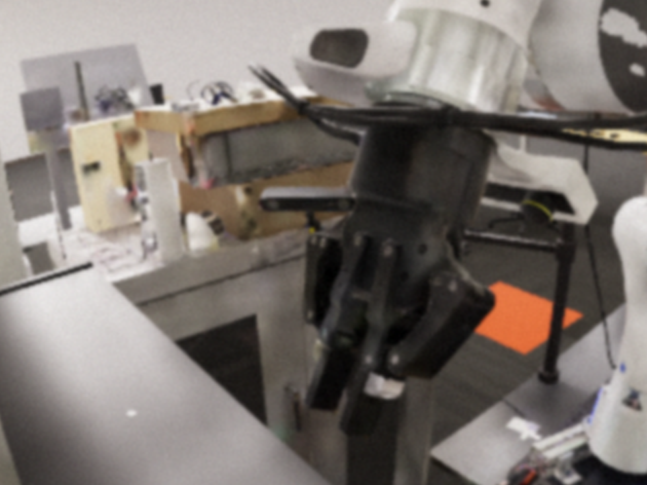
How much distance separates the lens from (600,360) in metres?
1.185

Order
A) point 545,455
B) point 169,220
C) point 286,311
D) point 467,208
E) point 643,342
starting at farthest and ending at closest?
point 286,311
point 169,220
point 545,455
point 643,342
point 467,208

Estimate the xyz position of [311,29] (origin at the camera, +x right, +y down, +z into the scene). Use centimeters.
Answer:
(-0.4, -11.6, 29.9)

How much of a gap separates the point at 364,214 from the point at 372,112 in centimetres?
8.3

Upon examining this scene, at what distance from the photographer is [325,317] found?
0.330m

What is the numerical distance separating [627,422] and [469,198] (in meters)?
0.661

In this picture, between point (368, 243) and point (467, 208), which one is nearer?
point (467, 208)

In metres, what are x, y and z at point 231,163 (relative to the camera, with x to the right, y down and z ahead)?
(-0.178, -0.156, 1.101)

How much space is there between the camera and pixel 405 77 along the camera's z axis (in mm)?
283

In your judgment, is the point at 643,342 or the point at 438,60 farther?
the point at 643,342

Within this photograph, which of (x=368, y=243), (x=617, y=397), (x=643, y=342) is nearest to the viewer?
(x=368, y=243)

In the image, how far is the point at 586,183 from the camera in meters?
0.322

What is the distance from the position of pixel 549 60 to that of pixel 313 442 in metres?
1.249

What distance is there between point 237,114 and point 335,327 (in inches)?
32.56

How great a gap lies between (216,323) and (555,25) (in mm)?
950

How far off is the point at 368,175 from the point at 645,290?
24.66 inches

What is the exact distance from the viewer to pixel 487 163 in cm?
29.9

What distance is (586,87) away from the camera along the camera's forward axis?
319 millimetres

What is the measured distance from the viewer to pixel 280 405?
1.300 metres

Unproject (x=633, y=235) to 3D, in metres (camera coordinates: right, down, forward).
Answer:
(0.440, -0.020, 0.733)

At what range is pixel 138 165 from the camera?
1.030m

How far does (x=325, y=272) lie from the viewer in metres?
0.367

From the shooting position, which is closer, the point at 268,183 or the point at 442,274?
the point at 442,274
